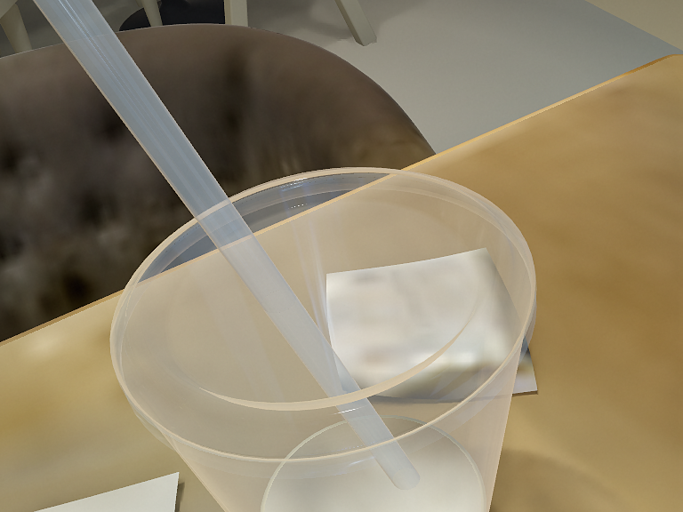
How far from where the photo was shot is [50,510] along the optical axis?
28.4cm

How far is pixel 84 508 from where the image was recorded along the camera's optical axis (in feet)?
0.927

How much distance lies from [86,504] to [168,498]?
2.8 centimetres

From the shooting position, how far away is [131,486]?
288 millimetres

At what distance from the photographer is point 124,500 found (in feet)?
0.929

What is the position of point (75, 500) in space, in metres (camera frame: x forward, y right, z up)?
(0.286, -0.092, -0.085)

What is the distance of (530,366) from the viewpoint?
303 mm

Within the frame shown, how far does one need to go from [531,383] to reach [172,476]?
5.17 inches

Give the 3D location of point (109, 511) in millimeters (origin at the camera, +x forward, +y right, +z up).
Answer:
(280, -78, -87)

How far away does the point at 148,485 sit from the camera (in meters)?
0.287

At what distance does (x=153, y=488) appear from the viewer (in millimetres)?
286

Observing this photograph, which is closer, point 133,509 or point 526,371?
point 133,509

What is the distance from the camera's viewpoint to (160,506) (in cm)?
28.1

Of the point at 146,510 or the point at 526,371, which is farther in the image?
the point at 526,371
